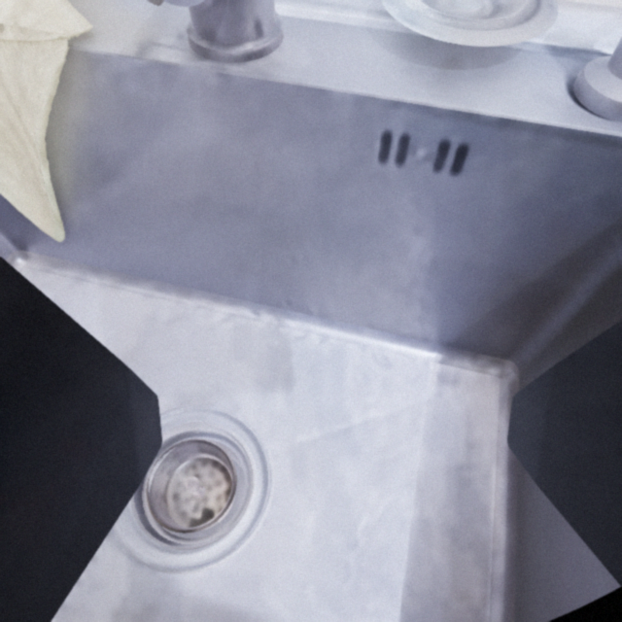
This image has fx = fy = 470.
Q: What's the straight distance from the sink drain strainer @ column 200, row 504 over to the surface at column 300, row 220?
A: 237 mm
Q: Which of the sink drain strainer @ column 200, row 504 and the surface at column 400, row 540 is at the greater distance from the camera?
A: The sink drain strainer @ column 200, row 504
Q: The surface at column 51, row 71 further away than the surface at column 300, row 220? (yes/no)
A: No
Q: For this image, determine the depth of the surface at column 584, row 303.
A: 288 mm
